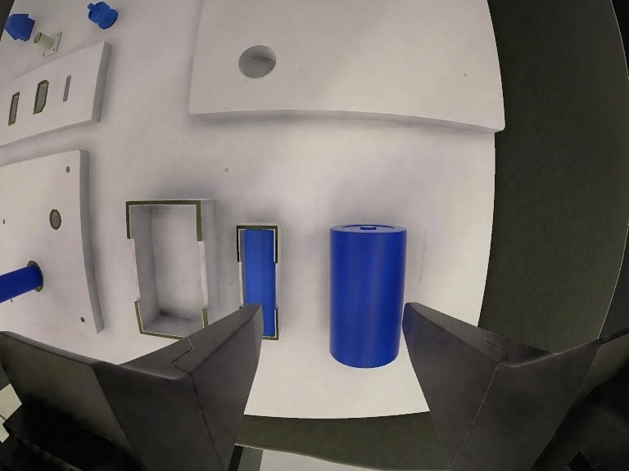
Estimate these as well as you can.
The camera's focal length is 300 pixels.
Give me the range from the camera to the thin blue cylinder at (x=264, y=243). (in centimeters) 12.4 cm.
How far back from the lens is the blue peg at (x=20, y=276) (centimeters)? 11.5 cm.
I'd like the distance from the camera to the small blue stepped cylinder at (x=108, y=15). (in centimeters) 11.1 cm.
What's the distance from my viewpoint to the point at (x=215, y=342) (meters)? 0.062 m.
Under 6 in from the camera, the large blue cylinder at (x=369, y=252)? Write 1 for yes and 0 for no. 1
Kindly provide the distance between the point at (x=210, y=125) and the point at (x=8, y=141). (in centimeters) 16.5 cm.
